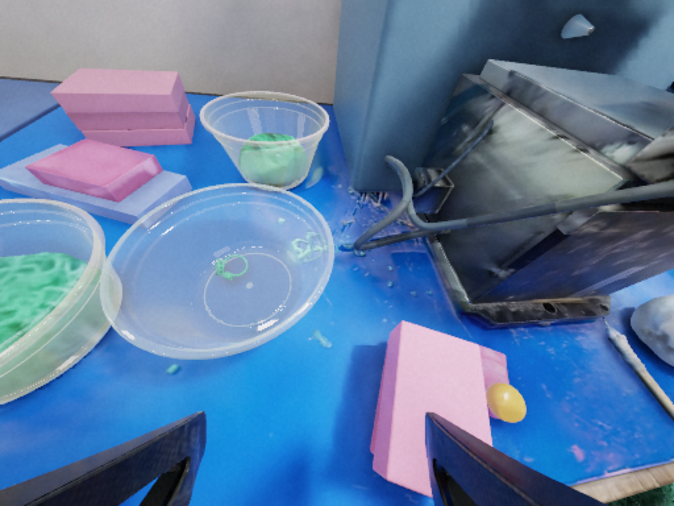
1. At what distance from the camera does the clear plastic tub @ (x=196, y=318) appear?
Approximately 16.6 cm.
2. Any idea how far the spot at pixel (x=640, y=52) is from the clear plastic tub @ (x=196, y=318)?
Approximately 44.6 cm.
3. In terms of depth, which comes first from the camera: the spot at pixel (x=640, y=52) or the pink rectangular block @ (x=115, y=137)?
It's the spot at pixel (x=640, y=52).
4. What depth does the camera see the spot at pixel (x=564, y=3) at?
The depth is 16.2 cm.
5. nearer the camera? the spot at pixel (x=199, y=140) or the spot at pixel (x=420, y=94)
Should be the spot at pixel (x=420, y=94).
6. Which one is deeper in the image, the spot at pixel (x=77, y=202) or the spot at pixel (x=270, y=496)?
The spot at pixel (x=77, y=202) sits farther back.
